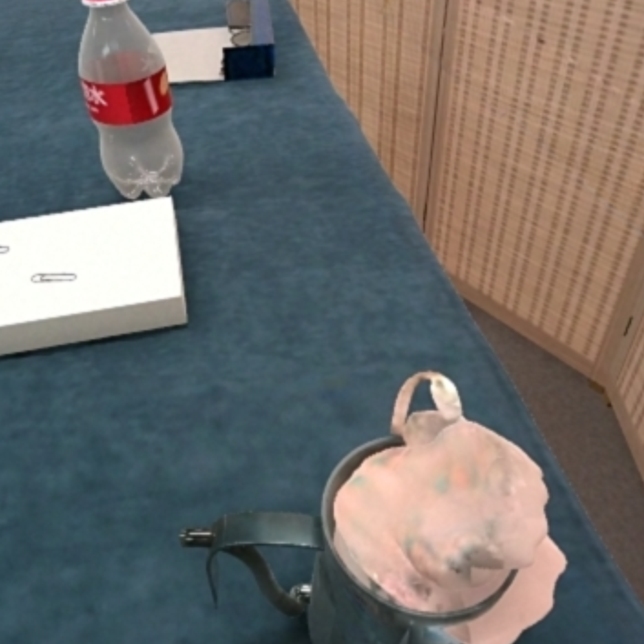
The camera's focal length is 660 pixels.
The width of the clear bottle at pixel <112, 33> is 5.6cm.
The longest side of the clear bottle at pixel <112, 33> is approximately 12.8cm.
